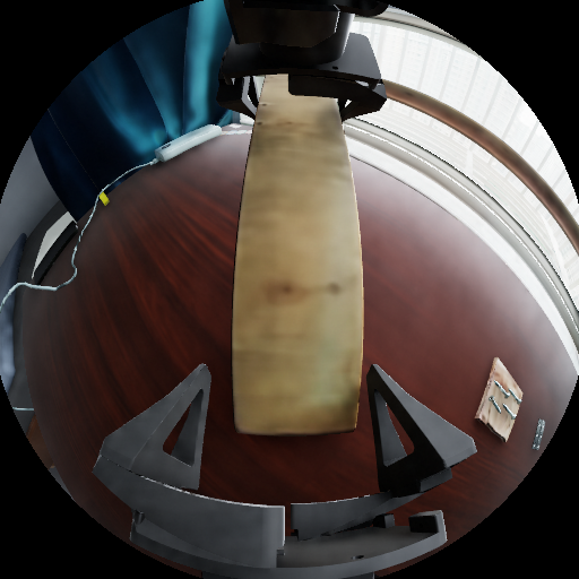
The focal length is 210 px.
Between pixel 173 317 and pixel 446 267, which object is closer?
pixel 173 317

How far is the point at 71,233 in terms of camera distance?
234 mm

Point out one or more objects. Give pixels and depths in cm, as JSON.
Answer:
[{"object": "white charging cable", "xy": [104, 198], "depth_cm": 27.0}, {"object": "white power bank", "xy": [193, 138], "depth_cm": 33.1}, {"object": "small light wooden board", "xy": [497, 373], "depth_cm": 13.3}, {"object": "light wooden plank", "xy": [309, 303], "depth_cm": 11.9}, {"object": "long rounded rod", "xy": [447, 118], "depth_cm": 16.1}]

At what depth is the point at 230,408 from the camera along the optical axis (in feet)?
0.459

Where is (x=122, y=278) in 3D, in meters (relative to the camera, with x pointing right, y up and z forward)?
(-0.202, 0.013, 0.195)

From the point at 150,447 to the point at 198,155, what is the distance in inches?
17.53

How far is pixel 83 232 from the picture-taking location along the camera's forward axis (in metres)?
0.240

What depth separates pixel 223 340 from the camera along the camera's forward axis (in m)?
0.166

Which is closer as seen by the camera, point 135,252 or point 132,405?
point 132,405

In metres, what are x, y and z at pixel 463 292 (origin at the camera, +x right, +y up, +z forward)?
(0.207, -0.003, 0.187)

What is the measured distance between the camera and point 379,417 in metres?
0.095

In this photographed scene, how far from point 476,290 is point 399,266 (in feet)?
0.402

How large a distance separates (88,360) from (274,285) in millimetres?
235

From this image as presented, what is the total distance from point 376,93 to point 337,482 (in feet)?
0.948

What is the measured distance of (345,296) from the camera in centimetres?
11.9

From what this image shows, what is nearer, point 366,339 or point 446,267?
point 366,339

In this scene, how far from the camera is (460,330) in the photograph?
0.166 meters

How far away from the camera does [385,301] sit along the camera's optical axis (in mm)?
183
